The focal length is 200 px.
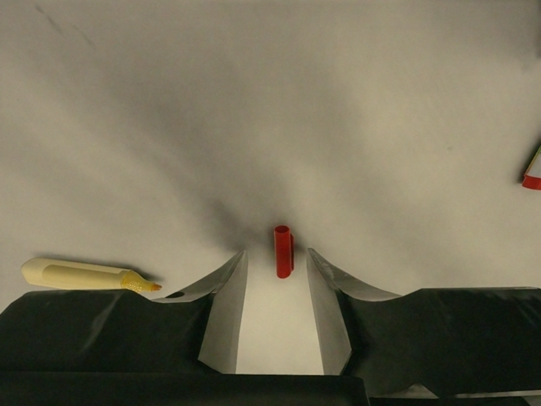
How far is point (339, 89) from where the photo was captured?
4.07 inches

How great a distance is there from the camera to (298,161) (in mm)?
121

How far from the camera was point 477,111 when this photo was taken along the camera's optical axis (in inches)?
4.18

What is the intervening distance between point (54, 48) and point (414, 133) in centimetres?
19.6

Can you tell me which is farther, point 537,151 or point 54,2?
point 537,151

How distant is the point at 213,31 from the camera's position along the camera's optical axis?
9.4 centimetres

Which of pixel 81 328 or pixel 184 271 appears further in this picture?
pixel 184 271

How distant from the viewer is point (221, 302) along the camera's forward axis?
0.081m

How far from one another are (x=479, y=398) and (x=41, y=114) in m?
0.477

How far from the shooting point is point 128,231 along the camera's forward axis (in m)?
0.149

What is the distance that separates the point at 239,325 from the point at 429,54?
0.569 ft

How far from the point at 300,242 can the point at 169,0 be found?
0.500 feet

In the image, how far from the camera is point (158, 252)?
0.517 ft

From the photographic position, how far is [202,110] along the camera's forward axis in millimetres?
110

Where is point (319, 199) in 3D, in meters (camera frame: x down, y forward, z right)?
(-0.003, 0.132, 0.033)

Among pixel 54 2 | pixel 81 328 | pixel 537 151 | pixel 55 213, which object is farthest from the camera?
pixel 55 213

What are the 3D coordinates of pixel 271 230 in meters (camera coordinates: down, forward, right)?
(0.020, 0.145, 0.001)
